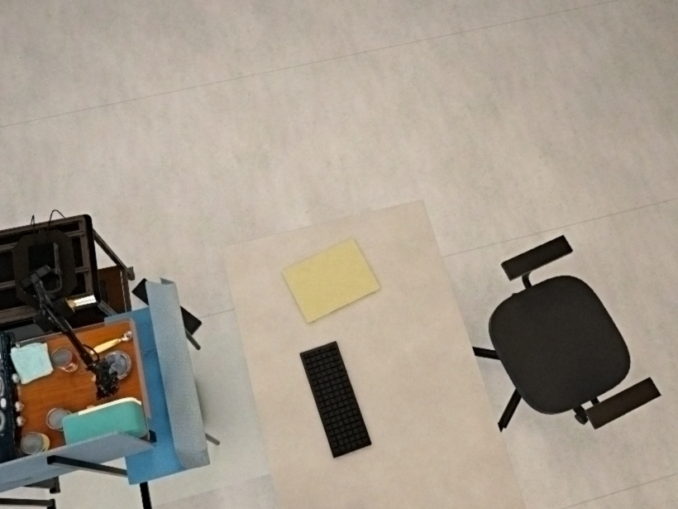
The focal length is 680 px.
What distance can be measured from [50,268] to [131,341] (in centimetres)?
36.9

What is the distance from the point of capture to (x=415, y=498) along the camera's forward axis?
6.936 ft

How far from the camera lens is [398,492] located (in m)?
2.12

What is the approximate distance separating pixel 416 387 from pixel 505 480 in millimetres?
406

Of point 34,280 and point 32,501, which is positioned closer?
point 34,280

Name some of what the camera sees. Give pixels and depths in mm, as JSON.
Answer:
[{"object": "computer keyboard", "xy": [338, 400], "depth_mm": 2206}, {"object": "light aqua folded cloth", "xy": [30, 366], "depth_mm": 2286}]

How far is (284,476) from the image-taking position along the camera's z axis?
2.14m

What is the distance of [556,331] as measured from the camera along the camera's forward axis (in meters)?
2.55

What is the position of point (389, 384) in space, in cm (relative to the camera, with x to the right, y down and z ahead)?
(16.9, 43.2, 224.3)

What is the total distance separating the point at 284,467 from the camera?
2150 mm

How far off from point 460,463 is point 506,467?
15.0 centimetres

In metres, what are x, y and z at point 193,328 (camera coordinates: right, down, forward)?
(-0.642, 0.325, 3.017)

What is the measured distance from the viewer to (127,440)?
80.85 inches

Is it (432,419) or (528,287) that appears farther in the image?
(528,287)

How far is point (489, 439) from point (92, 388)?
1.31 m

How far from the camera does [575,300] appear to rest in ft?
8.53

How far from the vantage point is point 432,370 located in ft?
7.41

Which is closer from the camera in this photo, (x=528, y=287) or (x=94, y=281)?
(x=94, y=281)
